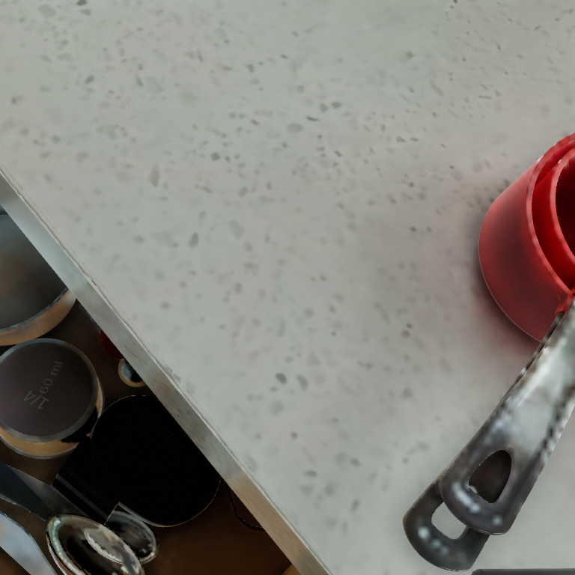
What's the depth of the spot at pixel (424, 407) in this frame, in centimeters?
20.3 centimetres

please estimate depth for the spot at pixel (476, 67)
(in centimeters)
25.8 centimetres

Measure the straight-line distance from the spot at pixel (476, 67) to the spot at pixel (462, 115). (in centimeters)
2.6 centimetres

